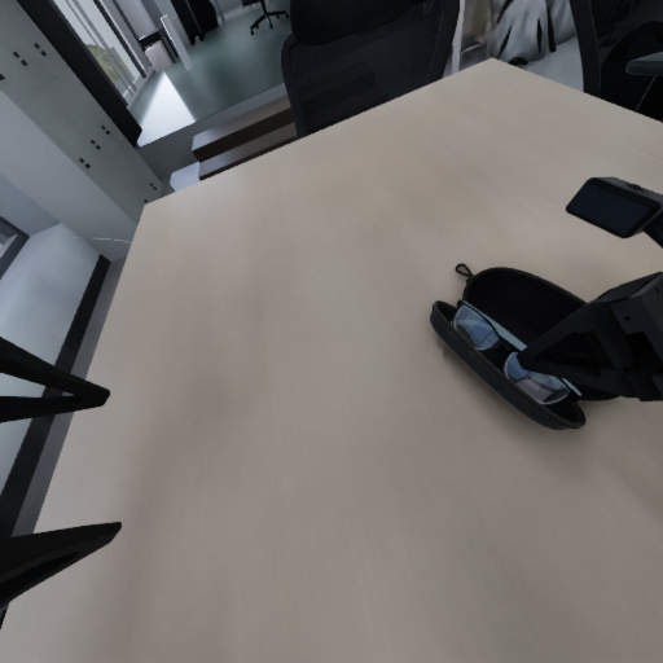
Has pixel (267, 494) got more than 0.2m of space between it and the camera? Yes
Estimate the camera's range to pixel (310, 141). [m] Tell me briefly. Pixel (310, 141) has a depth from the camera of 0.711m.
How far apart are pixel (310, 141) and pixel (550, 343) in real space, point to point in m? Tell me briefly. A straight line from pixel (310, 141) to pixel (550, 343) would be 0.741m long.
